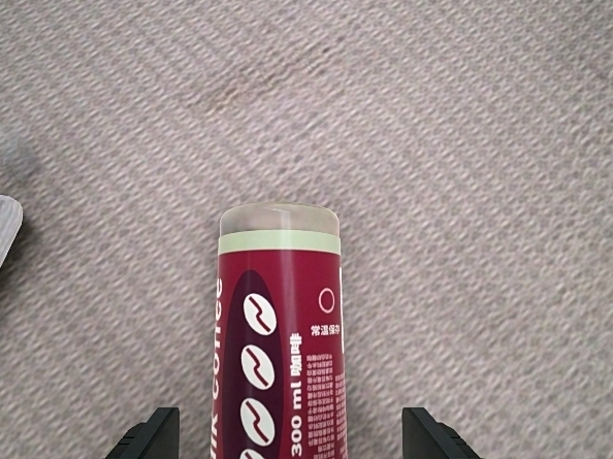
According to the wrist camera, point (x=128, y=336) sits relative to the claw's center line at 2.2 cm up.
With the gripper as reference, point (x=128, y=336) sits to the left.
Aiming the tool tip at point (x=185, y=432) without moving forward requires 4.8 cm left and 2.0 cm down.
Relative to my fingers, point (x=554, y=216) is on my right.
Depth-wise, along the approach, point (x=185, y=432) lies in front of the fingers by 4.2 cm.
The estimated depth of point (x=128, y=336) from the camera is 19.5 cm.
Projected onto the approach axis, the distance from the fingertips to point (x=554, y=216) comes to 5.7 cm.
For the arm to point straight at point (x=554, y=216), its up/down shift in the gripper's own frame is 8.2 cm up.
